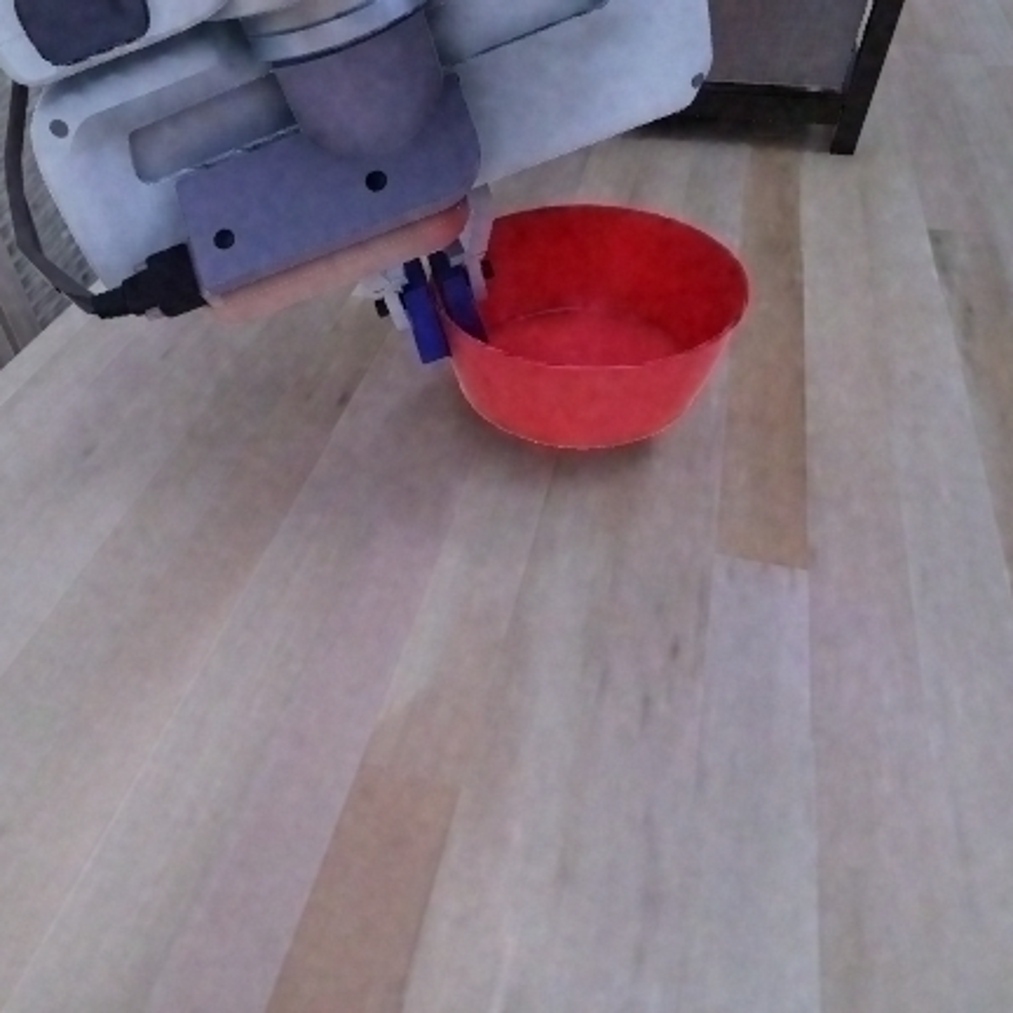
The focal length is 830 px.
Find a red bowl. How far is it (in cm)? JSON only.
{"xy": [589, 313], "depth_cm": 37.4}
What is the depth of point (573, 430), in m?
0.30
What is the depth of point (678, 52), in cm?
24.2
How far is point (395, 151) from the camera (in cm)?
22.7
